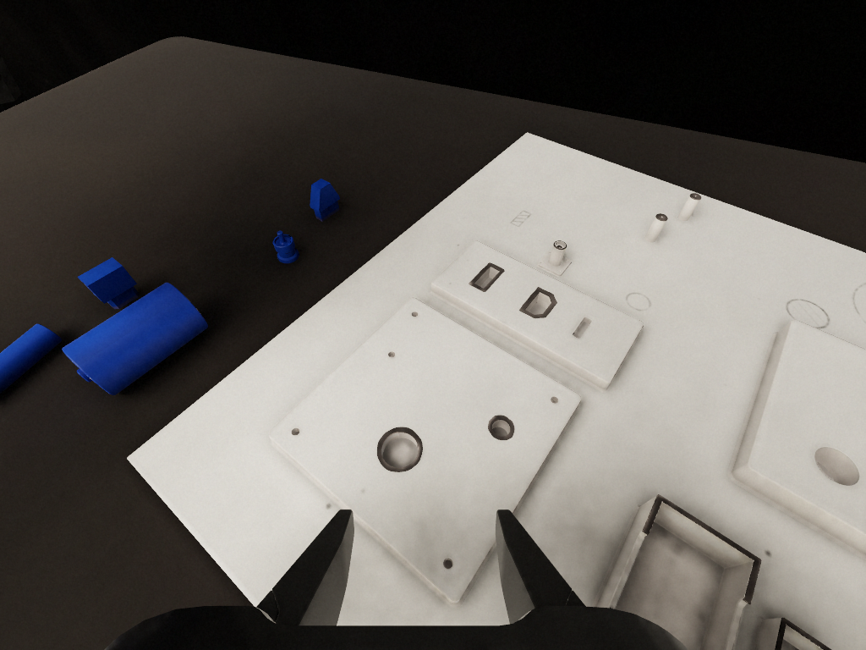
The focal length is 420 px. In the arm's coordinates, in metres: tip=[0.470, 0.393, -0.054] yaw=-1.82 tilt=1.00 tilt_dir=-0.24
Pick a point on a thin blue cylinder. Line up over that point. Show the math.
Thin blue cylinder: pixel (18, 352)
Spot straight below the gripper: (426, 546)
Gap right in the picture ≈ -0.224 m
Gap up in the picture ≈ 0.095 m
Picture right, in the arm's axes = (cos(yaw), sin(yaw)) = (cos(-1.82), sin(-1.82)) = (-0.247, -0.969)
Picture up, in the arm's axes = (-sin(yaw), cos(yaw)) = (0.969, -0.247)
Move = gap right × picture right + gap up × picture up = -0.224 × (-0.247, -0.969) + 0.095 × (0.969, -0.247) = (0.147, 0.194) m
Goal = tip + move = (0.470, 0.393) + (0.147, 0.194) = (0.617, 0.587) m
Distance to move = √(0.147² + 0.194²) = 0.243 m
Lined up already (within 0.02 m)? 0.243 ≥ 0.02, so no
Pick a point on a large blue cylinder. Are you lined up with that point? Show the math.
Large blue cylinder: pixel (109, 358)
Spot straight below the gripper: (426, 546)
Gap right in the picture ≈ -0.159 m
Gap up in the picture ≈ 0.081 m
Picture right, in the arm's axes = (cos(yaw), sin(yaw)) = (cos(-1.82), sin(-1.82)) = (-0.247, -0.969)
Picture up, in the arm's axes = (-sin(yaw), cos(yaw)) = (0.969, -0.247)
Move = gap right × picture right + gap up × picture up = -0.159 × (-0.247, -0.969) + 0.081 × (0.969, -0.247) = (0.118, 0.134) m
Goal = tip + move = (0.470, 0.393) + (0.118, 0.134) = (0.588, 0.527) m
Distance to move = √(0.118² + 0.134²) = 0.179 m
Lined up (within 0.02 m)? 0.179 ≥ 0.02, so no
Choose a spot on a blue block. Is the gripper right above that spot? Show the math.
Blue block: pixel (320, 197)
Spot straight below the gripper: (426, 546)
Gap right in the picture ≈ -0.080 m
Gap up in the picture ≈ 0.223 m
Picture right, in the arm's axes = (cos(yaw), sin(yaw)) = (cos(-1.82), sin(-1.82)) = (-0.247, -0.969)
Picture up, in the arm's axes = (-sin(yaw), cos(yaw)) = (0.969, -0.247)
Move = gap right × picture right + gap up × picture up = -0.080 × (-0.247, -0.969) + 0.223 × (0.969, -0.247) = (0.236, 0.022) m
Goal = tip + move = (0.470, 0.393) + (0.236, 0.022) = (0.706, 0.415) m
Distance to move = √(0.236² + 0.022²) = 0.237 m
Lined up (within 0.02 m)? 0.237 ≥ 0.02, so no
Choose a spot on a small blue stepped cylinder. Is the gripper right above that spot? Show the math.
Small blue stepped cylinder: pixel (283, 241)
Spot straight below the gripper: (426, 546)
Gap right in the picture ≈ -0.098 m
Gap up in the picture ≈ 0.182 m
Picture right, in the arm's axes = (cos(yaw), sin(yaw)) = (cos(-1.82), sin(-1.82)) = (-0.247, -0.969)
Picture up, in the arm's axes = (-sin(yaw), cos(yaw)) = (0.969, -0.247)
Move = gap right × picture right + gap up × picture up = -0.098 × (-0.247, -0.969) + 0.182 × (0.969, -0.247) = (0.201, 0.050) m
Goal = tip + move = (0.470, 0.393) + (0.201, 0.050) = (0.671, 0.443) m
Distance to move = √(0.201² + 0.050²) = 0.207 m
Lined up (within 0.02 m)? 0.207 ≥ 0.02, so no
